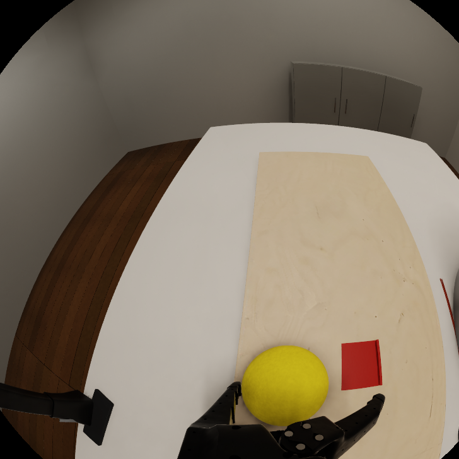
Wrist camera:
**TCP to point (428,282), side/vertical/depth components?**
23.0 centimeters right, then 6.5 centimeters up, then 4.0 centimeters forward.

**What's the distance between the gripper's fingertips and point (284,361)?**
2.9 centimeters.

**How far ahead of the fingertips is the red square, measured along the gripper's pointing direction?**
1.2 centimeters.

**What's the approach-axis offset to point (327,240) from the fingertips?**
10.1 centimeters.

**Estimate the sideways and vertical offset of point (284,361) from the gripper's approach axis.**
2.2 centimeters right, then 1.8 centimeters up.

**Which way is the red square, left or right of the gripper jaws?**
Right.

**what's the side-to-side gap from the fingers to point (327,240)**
9.7 centimeters right.

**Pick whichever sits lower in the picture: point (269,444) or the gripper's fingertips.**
Point (269,444).

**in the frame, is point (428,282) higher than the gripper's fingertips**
Yes.

